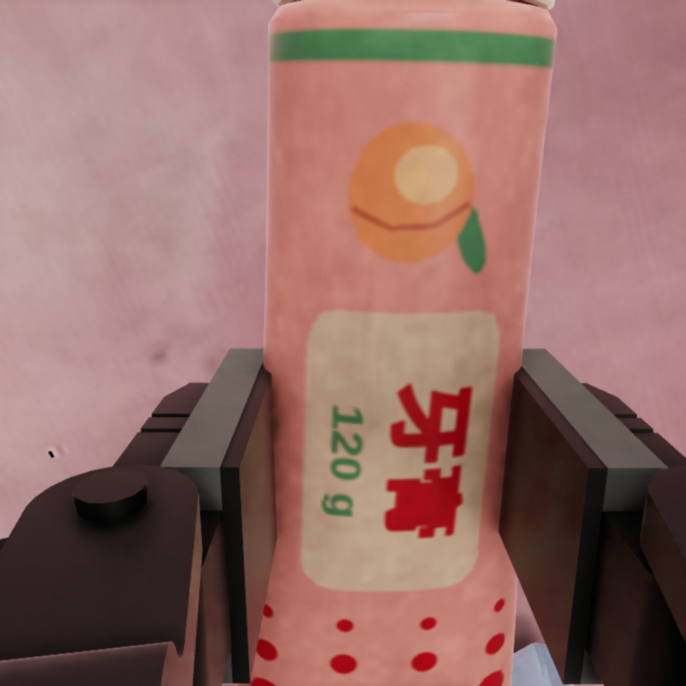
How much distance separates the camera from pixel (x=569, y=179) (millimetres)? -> ~218 mm
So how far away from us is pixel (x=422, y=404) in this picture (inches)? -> ~2.8 in
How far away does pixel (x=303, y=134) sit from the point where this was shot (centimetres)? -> ~6.2 cm
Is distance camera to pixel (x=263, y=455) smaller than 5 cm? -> no
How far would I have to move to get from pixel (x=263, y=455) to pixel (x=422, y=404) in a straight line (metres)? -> ~0.018 m
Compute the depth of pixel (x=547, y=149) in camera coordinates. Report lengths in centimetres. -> ~21.5 cm
